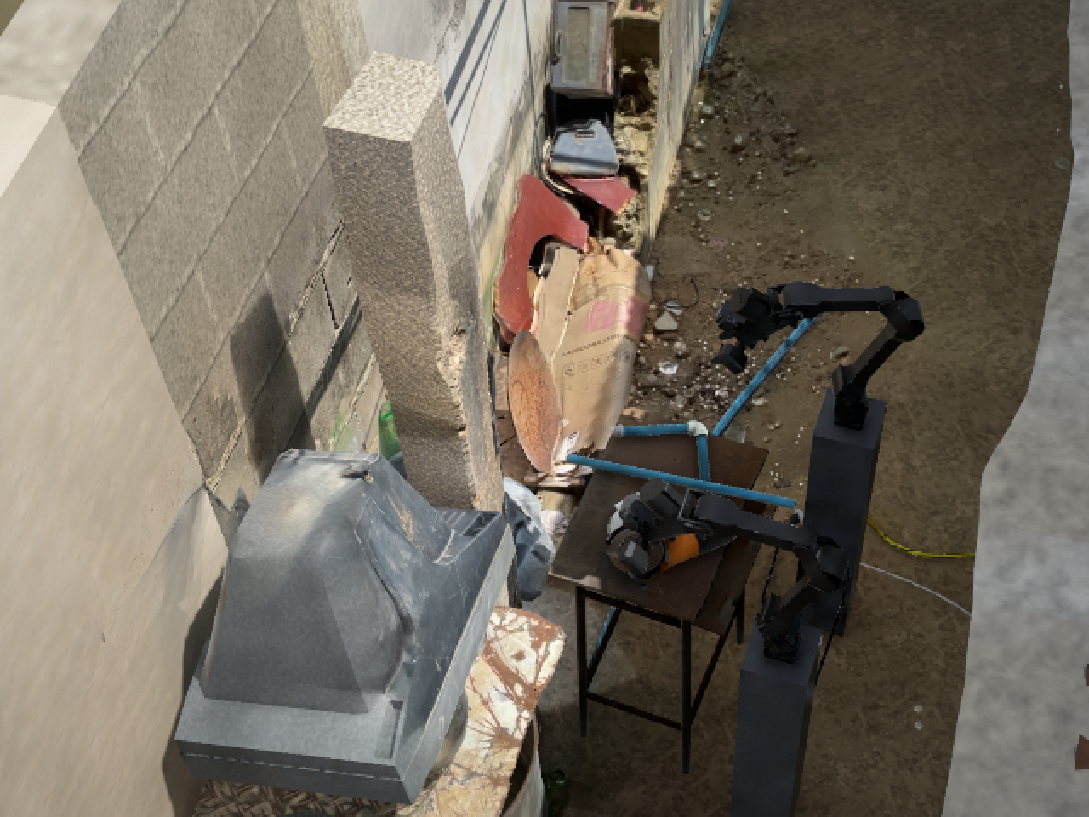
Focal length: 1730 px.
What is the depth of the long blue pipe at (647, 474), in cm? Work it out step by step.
True size ≈ 52.7 cm
Endpoints: (566, 458), (796, 504)
Size in pixels = √((796 - 566)² + (504 - 458)²) = 235 px
Depth = focal length × true size / size in pixels = 1730 × 52.7 / 235 = 388.0 cm
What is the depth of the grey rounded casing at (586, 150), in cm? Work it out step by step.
True size ≈ 19.6 cm
Endpoints: (551, 150), (615, 150)
Size in pixels = 615 - 551 = 64 px
Depth = focal length × true size / size in pixels = 1730 × 19.6 / 64 = 529.8 cm
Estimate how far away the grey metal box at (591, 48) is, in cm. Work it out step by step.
True size ≈ 17.8 cm
Endpoints: (554, 47), (613, 49)
Size in pixels = √((613 - 554)² + (49 - 47)²) = 59 px
Depth = focal length × true size / size in pixels = 1730 × 17.8 / 59 = 521.9 cm
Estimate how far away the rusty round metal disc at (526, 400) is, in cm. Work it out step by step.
True size ≈ 36.8 cm
Endpoints: (519, 330), (534, 467)
Size in pixels = √((534 - 519)² + (467 - 330)²) = 138 px
Depth = focal length × true size / size in pixels = 1730 × 36.8 / 138 = 461.3 cm
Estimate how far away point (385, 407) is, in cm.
371.1
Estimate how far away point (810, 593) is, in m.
3.355
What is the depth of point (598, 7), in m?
5.183
